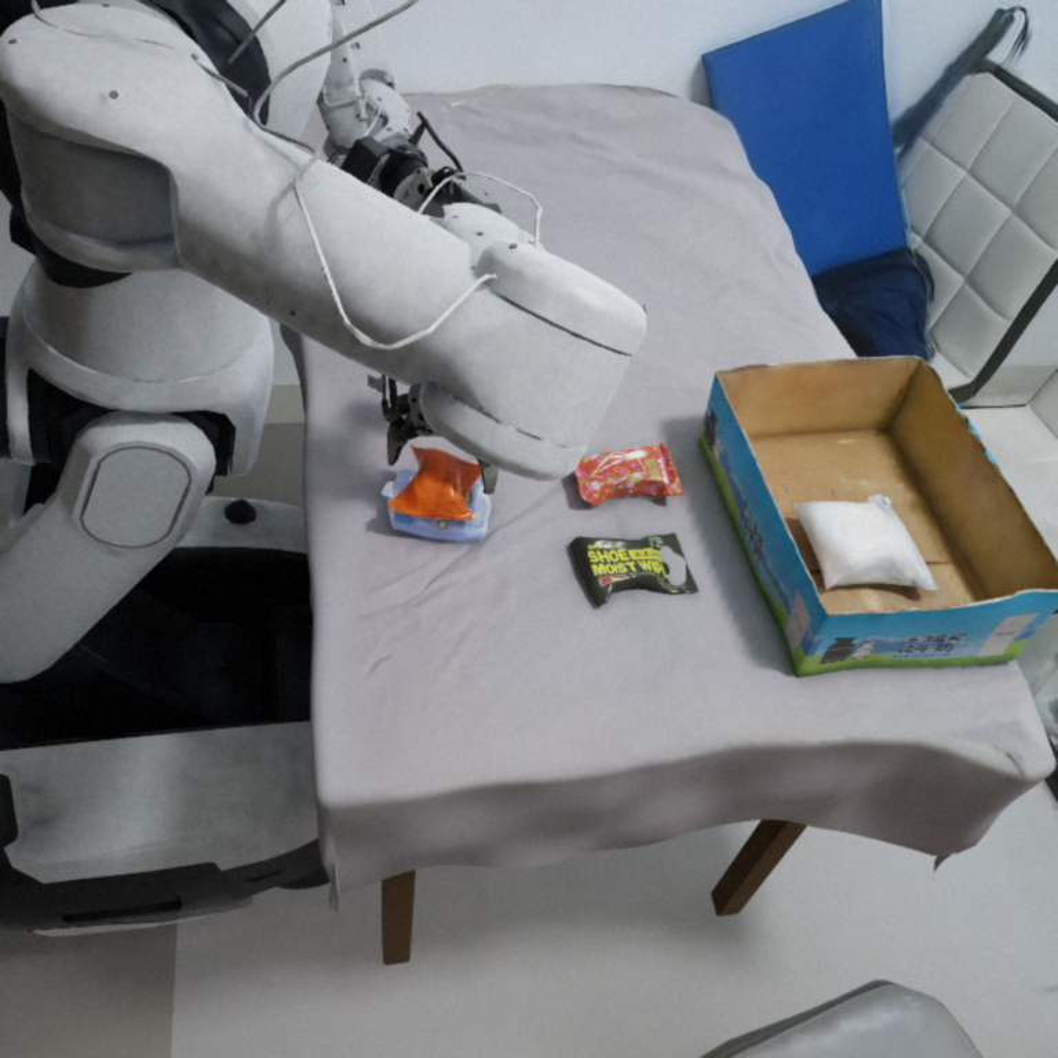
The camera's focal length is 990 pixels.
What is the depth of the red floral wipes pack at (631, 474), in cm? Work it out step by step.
True span ≈ 11.3 cm
Opposite edges: (578, 484), (674, 467)
Span in pixels = sqrt((674 - 578)^2 + (484 - 467)^2) = 97 px
Distance = focal length * true span / span in pixels = 990 * 11.3 / 97 = 115.3 cm
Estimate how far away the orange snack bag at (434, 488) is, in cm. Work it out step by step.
True span ≈ 7.2 cm
Opposite edges: (430, 517), (440, 449)
Span in pixels = sqrt((440 - 430)^2 + (517 - 449)^2) = 69 px
Distance = focal length * true span / span in pixels = 990 * 7.2 / 69 = 103.3 cm
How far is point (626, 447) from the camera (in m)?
1.18
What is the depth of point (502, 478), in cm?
112.2
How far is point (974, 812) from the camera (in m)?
1.05
